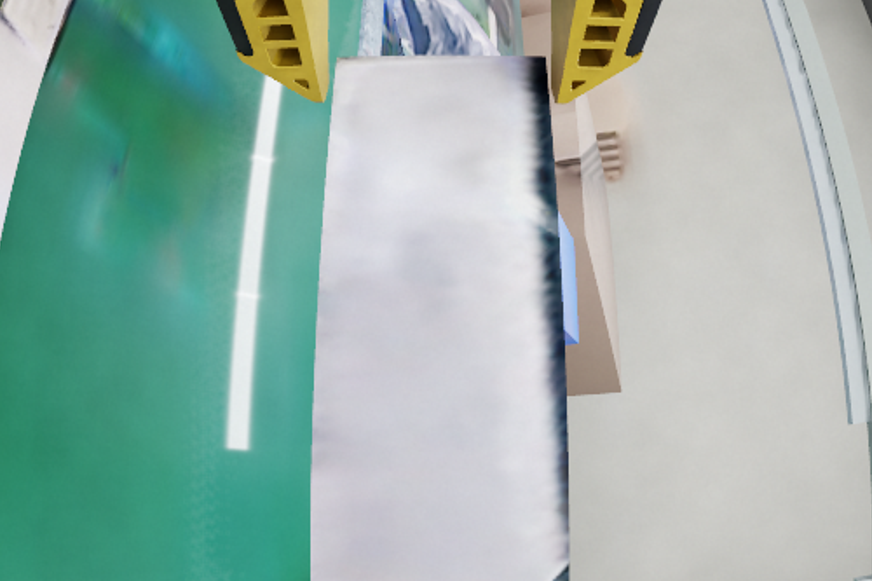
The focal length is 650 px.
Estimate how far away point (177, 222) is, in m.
0.41
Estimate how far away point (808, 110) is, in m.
1.02
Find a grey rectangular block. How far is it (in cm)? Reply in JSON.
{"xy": [414, 191], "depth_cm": 21.9}
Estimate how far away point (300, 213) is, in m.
0.56
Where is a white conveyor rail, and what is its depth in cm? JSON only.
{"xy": [14, 34], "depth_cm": 28.4}
